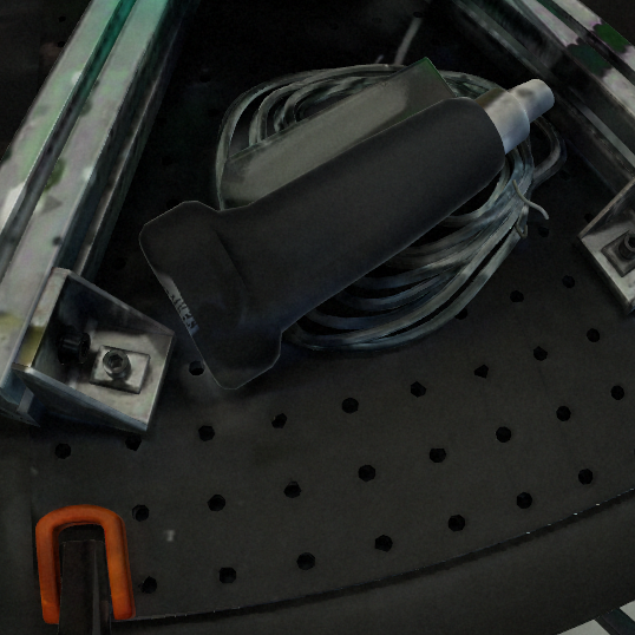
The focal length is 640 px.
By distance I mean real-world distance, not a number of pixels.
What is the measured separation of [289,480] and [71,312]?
9.3 cm

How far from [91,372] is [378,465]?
10.3cm

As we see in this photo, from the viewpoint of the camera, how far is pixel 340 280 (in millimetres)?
203

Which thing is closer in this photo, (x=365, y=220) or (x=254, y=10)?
(x=365, y=220)

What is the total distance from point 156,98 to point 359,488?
19.2cm

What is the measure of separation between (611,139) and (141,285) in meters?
0.218

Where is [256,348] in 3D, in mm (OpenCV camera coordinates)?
(-19, 10, 200)

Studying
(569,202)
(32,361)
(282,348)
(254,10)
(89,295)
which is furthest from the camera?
(254,10)

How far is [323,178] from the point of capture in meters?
0.202

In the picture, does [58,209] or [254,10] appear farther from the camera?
[254,10]

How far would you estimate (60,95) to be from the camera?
234mm

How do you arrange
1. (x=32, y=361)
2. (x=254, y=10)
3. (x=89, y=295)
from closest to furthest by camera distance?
(x=32, y=361)
(x=89, y=295)
(x=254, y=10)

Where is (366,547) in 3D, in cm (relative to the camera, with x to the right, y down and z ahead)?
(1.8, 7.5, 20.4)

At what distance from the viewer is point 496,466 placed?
21.8 cm

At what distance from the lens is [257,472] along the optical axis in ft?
0.700

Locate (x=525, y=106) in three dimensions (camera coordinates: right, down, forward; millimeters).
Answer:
(80, -73, 224)

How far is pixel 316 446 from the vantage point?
21.9 centimetres

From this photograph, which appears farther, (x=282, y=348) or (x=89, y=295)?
(x=282, y=348)

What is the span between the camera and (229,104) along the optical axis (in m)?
0.289

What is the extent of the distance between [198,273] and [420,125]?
88mm

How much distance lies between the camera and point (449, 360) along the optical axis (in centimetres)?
23.5

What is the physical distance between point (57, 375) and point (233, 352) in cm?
6.2

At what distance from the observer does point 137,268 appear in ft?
0.806
